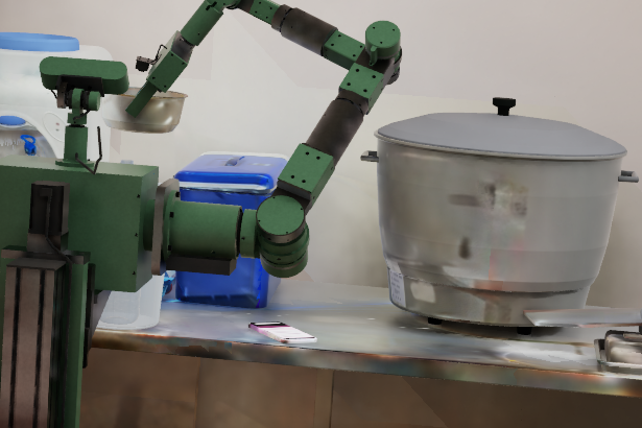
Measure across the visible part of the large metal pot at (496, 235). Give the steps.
Actual size ~ 46.7 cm
Edges: (379, 226), (607, 245)
Apparent size = sqrt((607 - 379)**2 + (245 - 226)**2) = 229 px
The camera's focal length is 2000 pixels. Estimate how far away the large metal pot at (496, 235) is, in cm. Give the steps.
Depth = focal length * actual size / apparent size = 2000 * 46.7 / 229 = 407.9 cm
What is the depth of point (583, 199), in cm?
398.4
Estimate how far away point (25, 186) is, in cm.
340.7
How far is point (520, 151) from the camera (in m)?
3.92
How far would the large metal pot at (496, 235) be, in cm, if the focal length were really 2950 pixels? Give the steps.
Depth = focal length * actual size / apparent size = 2950 * 46.7 / 229 = 601.6 cm
